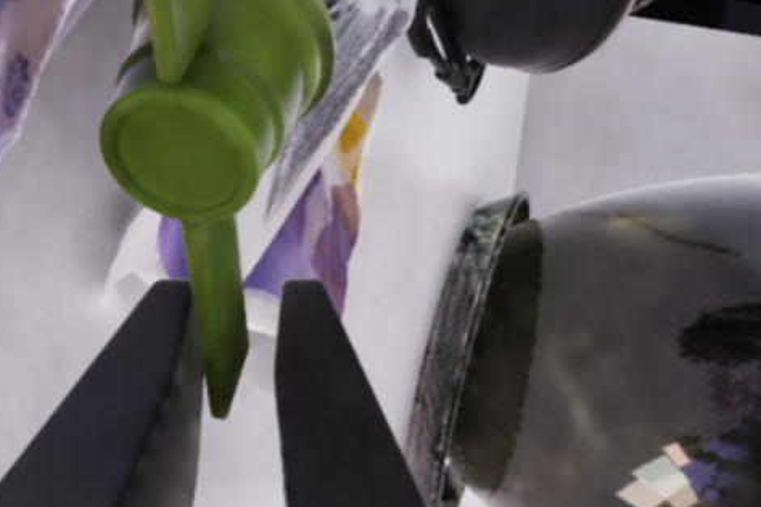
The gripper tips — how far from the surface at x=440, y=432? Report lengths in millimeters. roughly 343 mm
The gripper must shift which way to line up with the surface at x=475, y=50, left or right? right
In order to align with the surface at x=12, y=343, should the arm translate left or right? left
